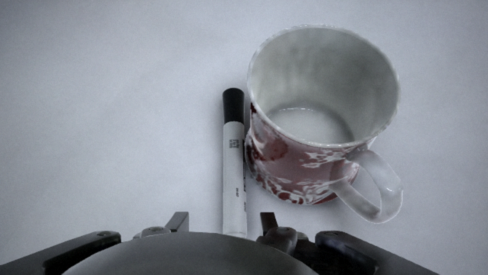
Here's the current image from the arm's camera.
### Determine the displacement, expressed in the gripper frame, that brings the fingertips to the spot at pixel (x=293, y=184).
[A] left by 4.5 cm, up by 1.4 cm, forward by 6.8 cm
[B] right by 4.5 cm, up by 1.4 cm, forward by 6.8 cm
[B]

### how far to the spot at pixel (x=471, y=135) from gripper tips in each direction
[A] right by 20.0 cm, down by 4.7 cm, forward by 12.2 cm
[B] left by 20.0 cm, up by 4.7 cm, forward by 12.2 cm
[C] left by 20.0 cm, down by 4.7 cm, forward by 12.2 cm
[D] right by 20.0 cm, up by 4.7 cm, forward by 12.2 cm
[D]

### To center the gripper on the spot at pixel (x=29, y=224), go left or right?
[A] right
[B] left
[B]

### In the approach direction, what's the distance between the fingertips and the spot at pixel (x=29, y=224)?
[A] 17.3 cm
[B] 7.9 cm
[B]

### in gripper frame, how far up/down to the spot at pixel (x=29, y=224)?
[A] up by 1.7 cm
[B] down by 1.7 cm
[B]

